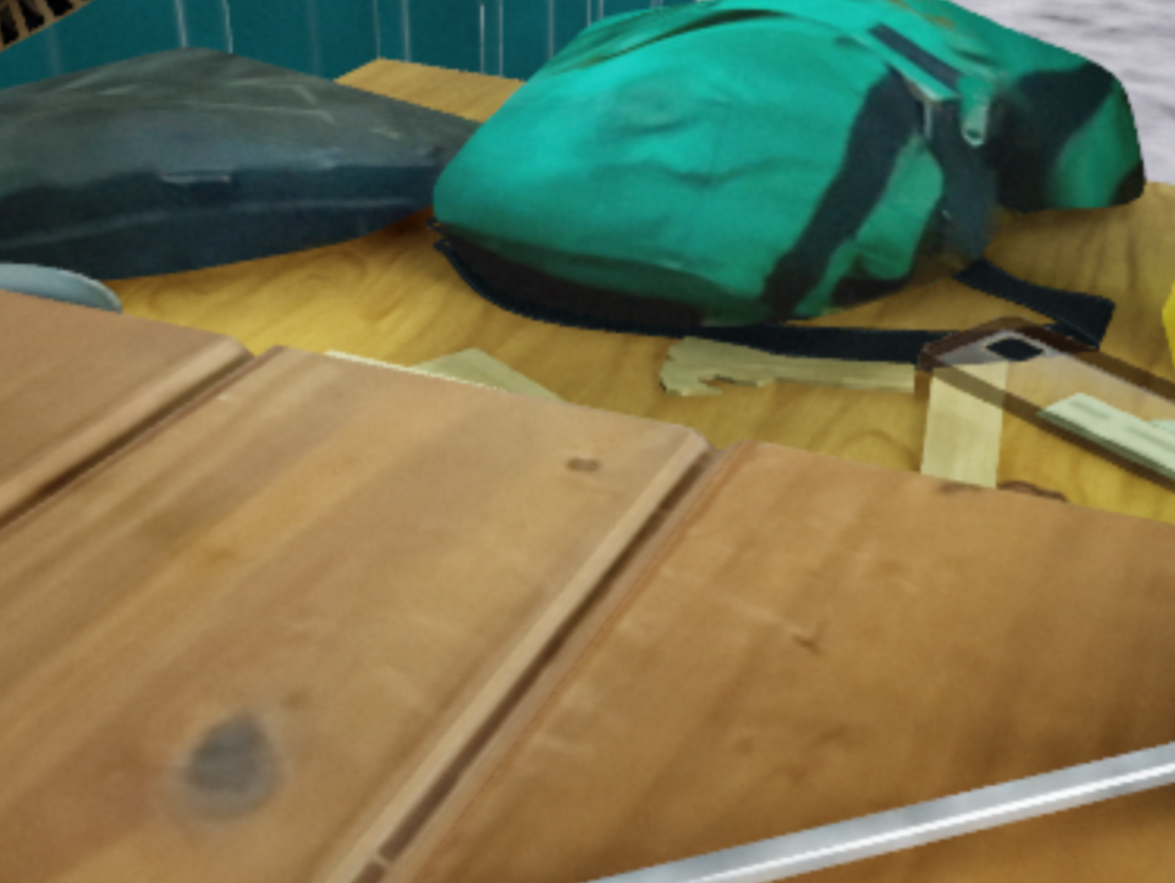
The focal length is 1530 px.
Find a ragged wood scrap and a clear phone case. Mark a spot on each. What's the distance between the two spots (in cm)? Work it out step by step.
Ragged wood scrap: pixel (761, 372), depth ≈ 75.6 cm
Clear phone case: pixel (1047, 375), depth ≈ 76.5 cm
Offset across the image ≈ 14.4 cm
Depth offset = 76.5 - 75.6 = 0.9 cm
Straight-line distance = √(offset across the image² + depth offset²) = √(14.4² + 0.9²) = 14.4 cm
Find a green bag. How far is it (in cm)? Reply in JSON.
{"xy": [727, 117], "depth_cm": 77.0}
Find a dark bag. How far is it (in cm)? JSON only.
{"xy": [240, 193], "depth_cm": 81.8}
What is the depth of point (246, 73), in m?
0.965
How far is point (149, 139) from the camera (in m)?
0.788
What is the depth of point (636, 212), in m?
0.780
